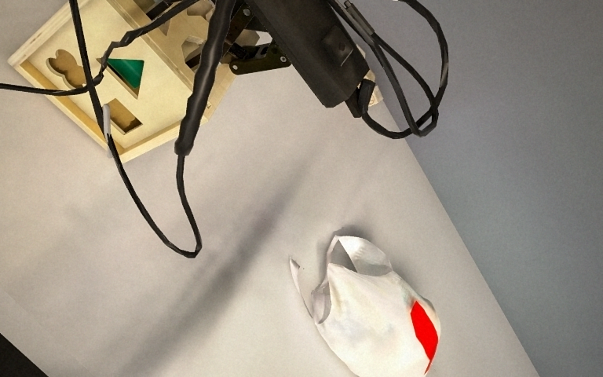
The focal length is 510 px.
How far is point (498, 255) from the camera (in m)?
1.174
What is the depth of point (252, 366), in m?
0.601
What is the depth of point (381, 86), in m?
1.031
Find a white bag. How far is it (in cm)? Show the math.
Location: (384, 305)
Edge pixels: (333, 350), (405, 281)
Apparent size = √((405 − 333)² + (350 − 281)²) = 100 px
Physical size ≈ 15.0 cm
Distance from the camera = focal length × physical size ÷ apparent size = 510 × 15.0 ÷ 100 = 76.5 cm
